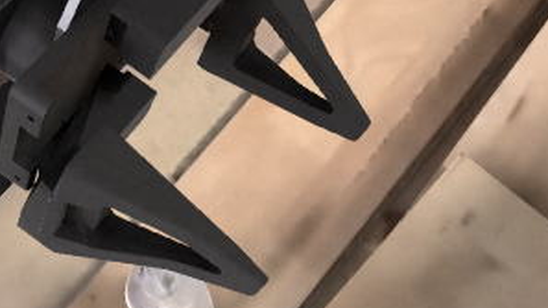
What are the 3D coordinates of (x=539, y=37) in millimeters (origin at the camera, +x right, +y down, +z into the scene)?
(148, -65, 498)

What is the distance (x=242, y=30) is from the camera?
1.170ft

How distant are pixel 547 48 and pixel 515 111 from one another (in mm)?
43

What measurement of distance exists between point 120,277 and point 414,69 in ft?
0.72

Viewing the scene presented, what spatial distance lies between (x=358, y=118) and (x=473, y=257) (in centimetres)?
11.6

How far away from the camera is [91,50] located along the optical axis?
12.48 inches

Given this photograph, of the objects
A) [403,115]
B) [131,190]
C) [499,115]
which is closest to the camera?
[131,190]

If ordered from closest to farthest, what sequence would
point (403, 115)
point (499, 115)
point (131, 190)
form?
point (131, 190)
point (499, 115)
point (403, 115)

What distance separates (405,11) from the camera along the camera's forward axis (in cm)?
58.3

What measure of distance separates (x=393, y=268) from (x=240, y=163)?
0.15 meters

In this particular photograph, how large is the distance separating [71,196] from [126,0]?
0.07 metres

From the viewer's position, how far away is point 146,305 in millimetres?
445

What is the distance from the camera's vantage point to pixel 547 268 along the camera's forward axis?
42.3cm

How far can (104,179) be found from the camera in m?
0.28

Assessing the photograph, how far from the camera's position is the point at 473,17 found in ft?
1.91

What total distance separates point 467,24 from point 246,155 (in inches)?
6.58

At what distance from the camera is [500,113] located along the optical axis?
0.48 meters

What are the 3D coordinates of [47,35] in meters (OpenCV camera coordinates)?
(-0.076, -0.039, 0.309)

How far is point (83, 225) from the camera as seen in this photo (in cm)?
31.8

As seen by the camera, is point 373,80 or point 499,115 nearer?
point 499,115

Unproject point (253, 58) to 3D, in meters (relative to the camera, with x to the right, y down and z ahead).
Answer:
(-0.008, -0.040, 0.380)

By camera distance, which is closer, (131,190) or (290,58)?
(131,190)
